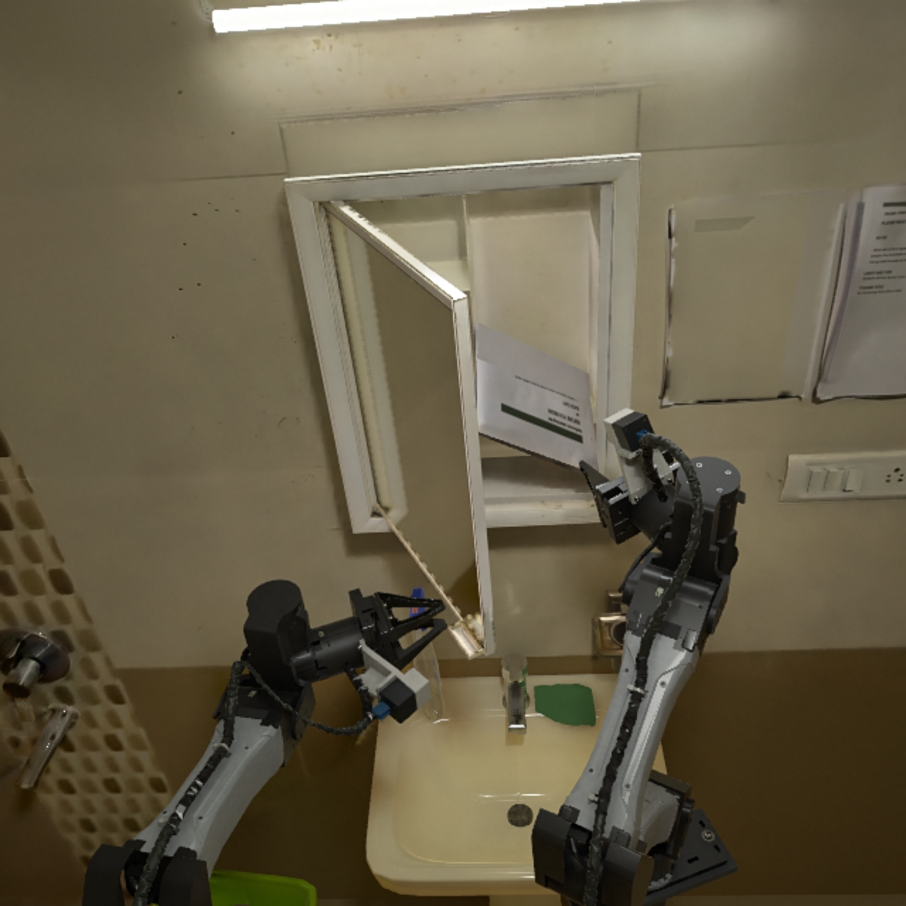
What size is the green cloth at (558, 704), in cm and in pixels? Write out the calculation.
Actual size ≈ 10.3 cm
Endpoints: (535, 704), (594, 704)
Size in pixels = 594 - 535 = 59 px
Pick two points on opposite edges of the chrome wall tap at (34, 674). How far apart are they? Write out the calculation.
Actual size ≈ 11.9 cm
Endpoints: (4, 674), (67, 674)
Size in pixels = 67 - 4 = 63 px
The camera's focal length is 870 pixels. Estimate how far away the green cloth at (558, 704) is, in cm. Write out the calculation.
Depth = focal length · actual size / size in pixels = 870 · 10.3 / 59 = 151.9 cm
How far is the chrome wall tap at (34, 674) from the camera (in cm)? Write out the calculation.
Depth = focal length · actual size / size in pixels = 870 · 11.9 / 63 = 164.3 cm
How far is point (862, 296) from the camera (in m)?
1.122
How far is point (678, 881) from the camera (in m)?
1.059
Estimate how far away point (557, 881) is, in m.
0.776
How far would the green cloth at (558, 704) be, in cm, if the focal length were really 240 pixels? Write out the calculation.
Depth = focal length · actual size / size in pixels = 240 · 10.3 / 59 = 41.9 cm
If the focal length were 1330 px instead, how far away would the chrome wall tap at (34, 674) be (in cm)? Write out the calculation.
Depth = focal length · actual size / size in pixels = 1330 · 11.9 / 63 = 251.2 cm
